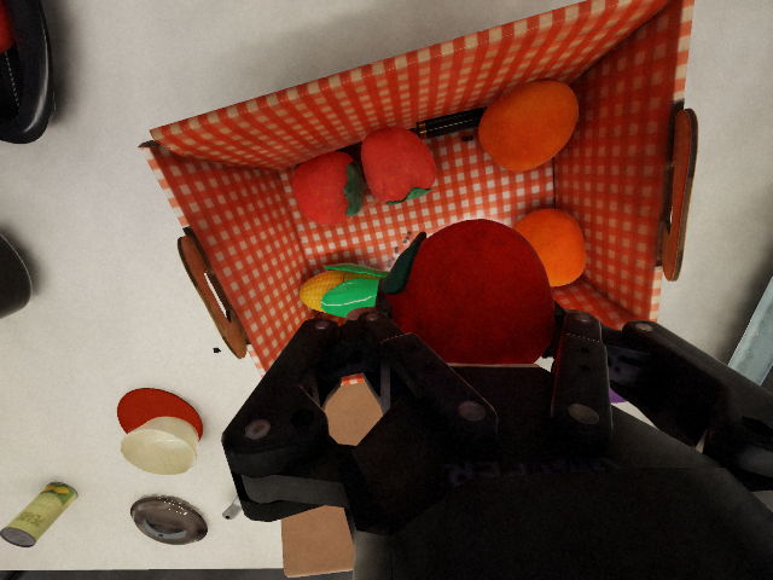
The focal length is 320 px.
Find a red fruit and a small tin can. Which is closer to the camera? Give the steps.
Red fruit: at (391, 154), depth ~ 20.8 cm
Small tin can: at (21, 534), depth ~ 41.6 cm
Depths: 20.8 < 41.6
Closer: red fruit
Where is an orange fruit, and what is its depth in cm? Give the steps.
Pixel: (507, 132)
Edge pixels: (508, 90), (553, 156)
Apparent size = sqrt((553 - 508)**2 + (156 - 90)**2) = 80 px
Real size ~ 4.9 cm
Distance from the camera = focal length * real size / apparent size = 320 * 4.9 / 80 = 19.6 cm
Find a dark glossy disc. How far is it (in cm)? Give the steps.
Pixel: (145, 516)
Edge pixels: (130, 508), (206, 534)
Apparent size = sqrt((206 - 130)**2 + (534 - 508)**2) = 80 px
Real size ~ 11.5 cm
Distance from the camera = focal length * real size / apparent size = 320 * 11.5 / 80 = 46.0 cm
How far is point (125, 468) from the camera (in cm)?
44.5
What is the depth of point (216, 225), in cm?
20.4
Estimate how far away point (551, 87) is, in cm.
18.3
